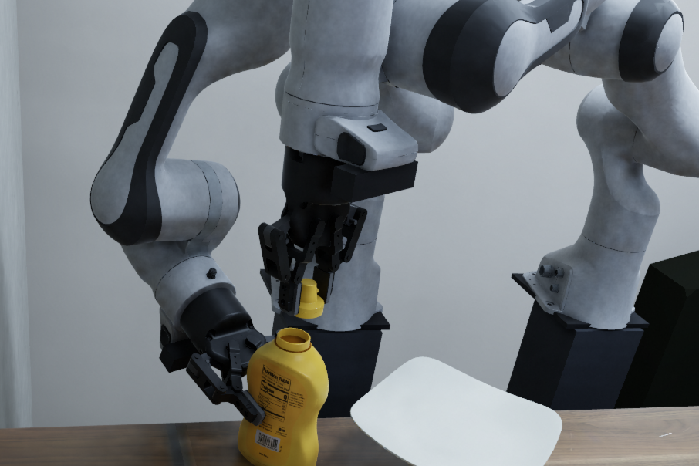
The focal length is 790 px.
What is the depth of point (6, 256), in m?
1.281
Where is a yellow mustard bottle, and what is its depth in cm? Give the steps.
Pixel: (295, 402)
Endpoints: (253, 397), (320, 408)
Size in the image = √((320 - 253)² + (408 - 397)²) = 68 px
Real size ≈ 7.7 cm
Depth = focal length · real size / size in the image = 790 · 7.7 / 68 = 89.5 cm
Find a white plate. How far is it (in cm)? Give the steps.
Pixel: (484, 417)
Endpoints: (371, 390), (544, 464)
Size in the image = √((544 - 371)² + (464 - 390)²) = 188 px
Real size ≈ 21.2 cm
Depth = focal length · real size / size in the image = 790 · 21.2 / 188 = 89.1 cm
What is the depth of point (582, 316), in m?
1.376
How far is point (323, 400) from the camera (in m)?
0.857
